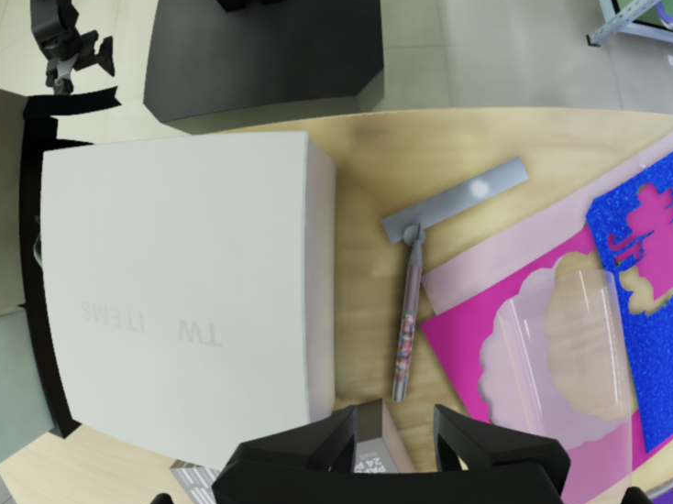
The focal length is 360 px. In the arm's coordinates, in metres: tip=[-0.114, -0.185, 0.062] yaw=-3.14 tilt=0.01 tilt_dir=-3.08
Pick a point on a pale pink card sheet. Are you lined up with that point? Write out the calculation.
Pale pink card sheet: pixel (450, 292)
Where the gripper would land: (391, 326)
Error right in the image ≈ 0.044 m
Error up in the image ≈ 0.026 m
Image right, in the arm's axes = (cos(yaw), sin(yaw)) = (cos(-3.14), sin(-3.14)) = (-1.000, -0.002)
Image up, in the arm's axes = (-sin(yaw), cos(yaw)) = (0.002, -1.000)
Move = error right * image right + error up * image up = 0.044 * (-1.000, -0.002) + 0.026 * (0.002, -1.000) = (-0.044, -0.026) m
New position = tip + move = (-0.114, -0.185) + (-0.044, -0.026) = (-0.158, -0.211) m
Length of the move = sqrt((-0.044)^2 + (-0.026)^2) = 0.051 m
Lined up (within 0.02 m)? 0.051 >= 0.02, so no
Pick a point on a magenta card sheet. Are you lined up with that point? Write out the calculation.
Magenta card sheet: pixel (464, 340)
Where the gripper would land: (391, 326)
Error right in the image ≈ 0.056 m
Error up in the image ≈ -0.011 m
Image right, in the arm's axes = (cos(yaw), sin(yaw)) = (cos(-3.14), sin(-3.14)) = (-1.000, -0.002)
Image up, in the arm's axes = (-sin(yaw), cos(yaw)) = (0.002, -1.000)
Move = error right * image right + error up * image up = 0.056 * (-1.000, -0.002) + (-0.011) * (0.002, -1.000) = (-0.056, 0.011) m
New position = tip + move = (-0.114, -0.185) + (-0.056, 0.011) = (-0.170, -0.174) m
Length of the move = sqrt((-0.056)^2 + 0.011^2) = 0.057 m
Lined up (within 0.02 m)? 0.057 >= 0.02, so no
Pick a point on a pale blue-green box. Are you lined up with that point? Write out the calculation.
Pale blue-green box: pixel (20, 388)
Where the gripper would land: (391, 326)
Error right in the image ≈ -0.344 m
Error up in the image ≈ -0.074 m
Image right, in the arm's axes = (cos(yaw), sin(yaw)) = (cos(-3.14), sin(-3.14)) = (-1.000, -0.002)
Image up, in the arm's axes = (-sin(yaw), cos(yaw)) = (0.002, -1.000)
Move = error right * image right + error up * image up = -0.344 * (-1.000, -0.002) + (-0.074) * (0.002, -1.000) = (0.344, 0.075) m
New position = tip + move = (-0.114, -0.185) + (0.344, 0.075) = (0.230, -0.110) m
Length of the move = sqrt(0.344^2 + 0.075^2) = 0.352 m
Lined up (within 0.02 m)? 0.352 >= 0.02, so no
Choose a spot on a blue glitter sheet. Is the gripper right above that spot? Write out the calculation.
Blue glitter sheet: pixel (665, 380)
Where the gripper would land: (391, 326)
Error right in the image ≈ 0.280 m
Error up in the image ≈ -0.082 m
Image right, in the arm's axes = (cos(yaw), sin(yaw)) = (cos(-3.14), sin(-3.14)) = (-1.000, -0.002)
Image up, in the arm's axes = (-sin(yaw), cos(yaw)) = (0.002, -1.000)
Move = error right * image right + error up * image up = 0.280 * (-1.000, -0.002) + (-0.082) * (0.002, -1.000) = (-0.280, 0.081) m
New position = tip + move = (-0.114, -0.185) + (-0.280, 0.081) = (-0.394, -0.104) m
Length of the move = sqrt((-0.280)^2 + 0.081^2) = 0.291 m
Lined up (within 0.02 m)? 0.291 >= 0.02, so no
